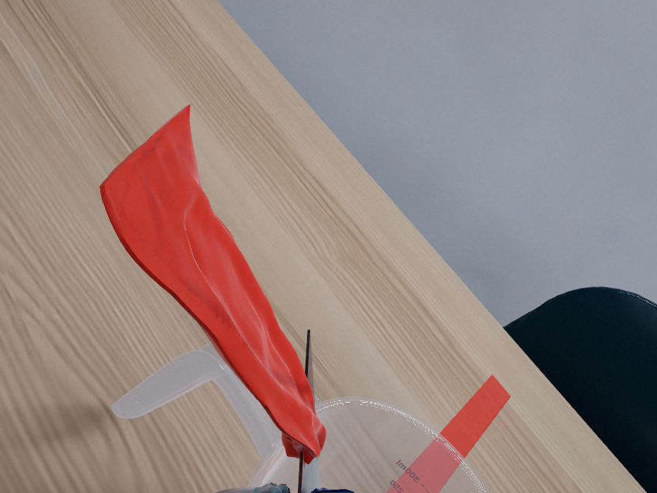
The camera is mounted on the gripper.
In the actual world, the point at x=135, y=481 is how far from the point at x=29, y=300? [mm]
89 millimetres
Pick the nearer of the point at x=412, y=276 and the point at x=135, y=481.
the point at x=135, y=481
Estimate, in the real 3D scene, the distance from the point at x=149, y=440 to the point at x=412, y=276. [mm]
242 millimetres
Estimate how far from the lens the point at x=37, y=259 is. [mm]
230 millimetres
The point at x=129, y=321 and the point at x=299, y=53: distance? [mm]
640 millimetres
checking depth order, the point at x=299, y=53 or the point at x=29, y=300 nearer the camera?
the point at x=29, y=300
Has the point at x=129, y=321 got more than 400 millimetres of space between it and the camera? Write 1 for yes and 0 for no.
0
